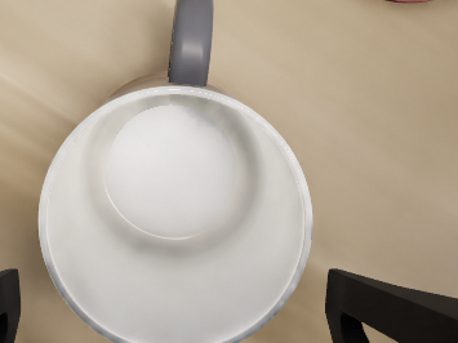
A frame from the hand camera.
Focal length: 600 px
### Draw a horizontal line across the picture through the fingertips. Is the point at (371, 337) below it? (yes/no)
yes

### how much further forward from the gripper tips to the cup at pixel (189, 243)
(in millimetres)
81

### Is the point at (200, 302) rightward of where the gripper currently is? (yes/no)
yes

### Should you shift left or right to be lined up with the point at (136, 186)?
left

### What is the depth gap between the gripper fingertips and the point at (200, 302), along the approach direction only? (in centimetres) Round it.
3

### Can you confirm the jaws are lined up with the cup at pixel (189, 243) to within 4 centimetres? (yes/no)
yes

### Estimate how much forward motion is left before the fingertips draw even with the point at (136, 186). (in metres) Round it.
0.09

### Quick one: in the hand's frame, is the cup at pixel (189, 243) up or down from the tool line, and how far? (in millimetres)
down 25

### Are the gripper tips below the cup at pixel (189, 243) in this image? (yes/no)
yes

